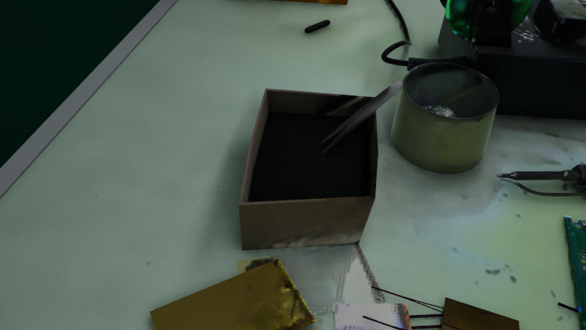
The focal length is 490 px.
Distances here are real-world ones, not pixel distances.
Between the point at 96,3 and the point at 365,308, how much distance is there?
0.546 m

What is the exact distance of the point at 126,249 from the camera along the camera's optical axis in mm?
376

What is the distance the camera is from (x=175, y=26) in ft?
2.011

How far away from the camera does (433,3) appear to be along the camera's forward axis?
2.252 feet

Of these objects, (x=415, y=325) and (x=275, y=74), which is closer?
(x=415, y=325)

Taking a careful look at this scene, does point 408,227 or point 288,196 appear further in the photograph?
point 408,227

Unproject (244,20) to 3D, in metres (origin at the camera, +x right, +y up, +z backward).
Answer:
(-0.062, 0.185, -0.632)

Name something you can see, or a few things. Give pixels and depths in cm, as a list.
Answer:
- olive green tin can (459,145): 42.5 cm

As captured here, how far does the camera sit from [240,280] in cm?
35.4

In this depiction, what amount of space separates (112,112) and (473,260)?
0.361m

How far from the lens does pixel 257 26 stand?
24.51 inches

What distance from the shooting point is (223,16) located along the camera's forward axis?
0.636 m

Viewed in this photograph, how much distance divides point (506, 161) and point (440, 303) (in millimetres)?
178

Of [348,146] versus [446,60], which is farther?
[446,60]

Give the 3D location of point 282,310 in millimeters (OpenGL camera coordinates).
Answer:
(-7, -100, -338)

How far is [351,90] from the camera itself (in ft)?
1.750

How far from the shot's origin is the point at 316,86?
53.6cm

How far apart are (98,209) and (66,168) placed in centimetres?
6.2
